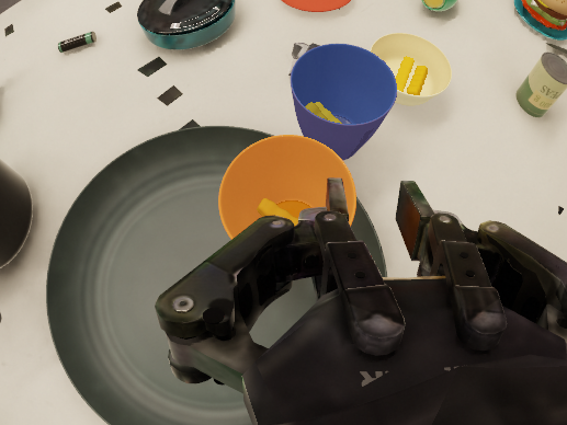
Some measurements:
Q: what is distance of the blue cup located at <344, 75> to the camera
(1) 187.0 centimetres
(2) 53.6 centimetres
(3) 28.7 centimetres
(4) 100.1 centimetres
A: (3) 28.7 centimetres
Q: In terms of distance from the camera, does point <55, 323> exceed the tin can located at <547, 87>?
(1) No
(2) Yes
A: (1) No
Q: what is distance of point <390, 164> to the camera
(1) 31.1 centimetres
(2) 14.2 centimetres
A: (1) 31.1 centimetres
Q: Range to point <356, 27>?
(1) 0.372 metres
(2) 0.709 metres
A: (1) 0.372 metres
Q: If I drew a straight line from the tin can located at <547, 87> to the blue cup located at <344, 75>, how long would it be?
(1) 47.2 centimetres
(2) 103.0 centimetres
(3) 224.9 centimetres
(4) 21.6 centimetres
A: (4) 21.6 centimetres
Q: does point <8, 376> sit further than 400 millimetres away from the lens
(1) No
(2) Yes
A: (1) No
